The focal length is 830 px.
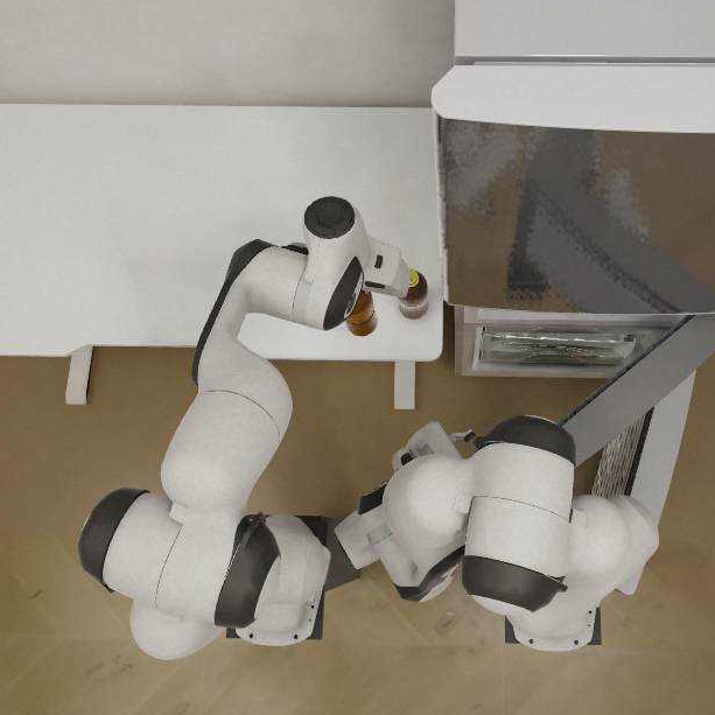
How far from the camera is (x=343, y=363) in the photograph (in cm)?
252.5

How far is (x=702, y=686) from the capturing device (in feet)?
7.34

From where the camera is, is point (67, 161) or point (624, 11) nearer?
point (624, 11)

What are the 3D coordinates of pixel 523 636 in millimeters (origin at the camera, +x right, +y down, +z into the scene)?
(298, 493, 1520)

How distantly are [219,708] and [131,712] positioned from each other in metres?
0.23

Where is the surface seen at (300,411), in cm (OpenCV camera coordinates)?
(-16.5, 15.4, 250.8)

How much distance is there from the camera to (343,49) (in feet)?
5.60

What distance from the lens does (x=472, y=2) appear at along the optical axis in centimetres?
82.2

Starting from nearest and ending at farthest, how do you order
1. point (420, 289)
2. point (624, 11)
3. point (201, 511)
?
point (624, 11) < point (201, 511) < point (420, 289)

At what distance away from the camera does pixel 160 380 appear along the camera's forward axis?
2.57 metres

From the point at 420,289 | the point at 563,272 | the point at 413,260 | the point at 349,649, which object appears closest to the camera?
the point at 563,272

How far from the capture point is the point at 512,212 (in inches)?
39.85

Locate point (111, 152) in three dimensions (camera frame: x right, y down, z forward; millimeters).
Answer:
(-565, -475, 1933)

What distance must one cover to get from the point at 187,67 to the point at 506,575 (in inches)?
54.27

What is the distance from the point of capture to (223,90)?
6.252 ft

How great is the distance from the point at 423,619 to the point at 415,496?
1489 millimetres

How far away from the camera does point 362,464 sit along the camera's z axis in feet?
8.06

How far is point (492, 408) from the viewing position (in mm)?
2449

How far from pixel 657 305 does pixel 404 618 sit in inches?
52.44

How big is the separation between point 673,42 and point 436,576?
0.73m

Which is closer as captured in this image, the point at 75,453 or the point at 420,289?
the point at 420,289

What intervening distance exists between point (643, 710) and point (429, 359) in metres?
1.21

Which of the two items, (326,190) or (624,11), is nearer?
(624,11)
